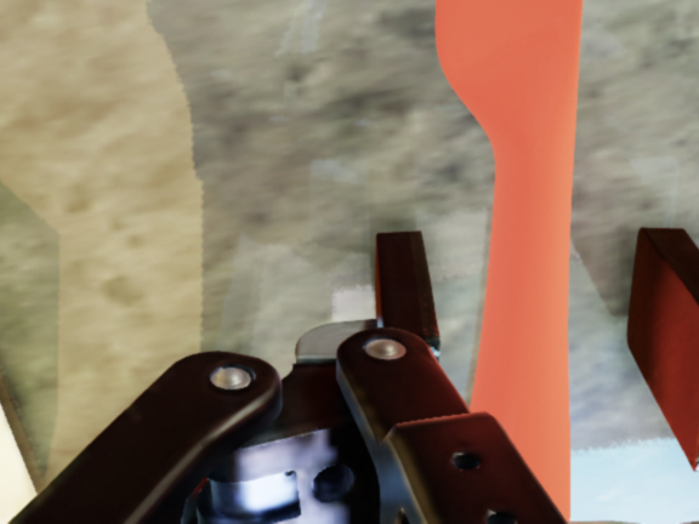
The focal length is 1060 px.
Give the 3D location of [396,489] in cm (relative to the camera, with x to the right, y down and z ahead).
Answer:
(0.5, 2.2, 10.3)

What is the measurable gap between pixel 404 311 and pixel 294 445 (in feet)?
0.09

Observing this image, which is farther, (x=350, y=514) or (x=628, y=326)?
(x=628, y=326)

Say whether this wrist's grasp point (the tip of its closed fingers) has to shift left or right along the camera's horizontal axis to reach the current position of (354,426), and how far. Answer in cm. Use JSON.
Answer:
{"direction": "left", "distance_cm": 2.8}

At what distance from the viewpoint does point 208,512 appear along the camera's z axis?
0.13 metres

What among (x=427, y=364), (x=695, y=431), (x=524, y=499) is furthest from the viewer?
(x=695, y=431)

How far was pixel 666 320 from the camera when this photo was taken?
0.15 meters

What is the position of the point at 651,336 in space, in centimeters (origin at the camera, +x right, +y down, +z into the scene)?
(4.6, 1.1, 16.1)

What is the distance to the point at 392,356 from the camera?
12.6 cm

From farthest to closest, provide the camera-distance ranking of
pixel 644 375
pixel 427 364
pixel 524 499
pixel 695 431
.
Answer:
pixel 644 375, pixel 695 431, pixel 427 364, pixel 524 499

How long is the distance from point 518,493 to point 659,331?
0.07m

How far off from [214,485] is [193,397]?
0.045 feet

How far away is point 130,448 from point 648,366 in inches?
3.48

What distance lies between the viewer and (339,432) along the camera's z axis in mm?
123

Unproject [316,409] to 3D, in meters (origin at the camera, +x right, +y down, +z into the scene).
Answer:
(-0.004, 0.018, 0.126)

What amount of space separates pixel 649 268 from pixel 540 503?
0.256ft

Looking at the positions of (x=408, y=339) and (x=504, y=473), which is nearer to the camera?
(x=504, y=473)

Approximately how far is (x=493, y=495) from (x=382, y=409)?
0.02 metres

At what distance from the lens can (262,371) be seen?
0.12 meters

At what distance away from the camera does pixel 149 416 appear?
0.373 ft

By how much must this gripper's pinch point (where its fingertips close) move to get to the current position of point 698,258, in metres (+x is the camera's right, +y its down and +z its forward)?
(0.023, -0.004, -0.018)

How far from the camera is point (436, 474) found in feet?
0.32

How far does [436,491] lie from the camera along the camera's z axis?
0.09 metres

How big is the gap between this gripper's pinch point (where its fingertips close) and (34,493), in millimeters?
94

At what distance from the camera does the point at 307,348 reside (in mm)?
138

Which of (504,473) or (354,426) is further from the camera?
(354,426)
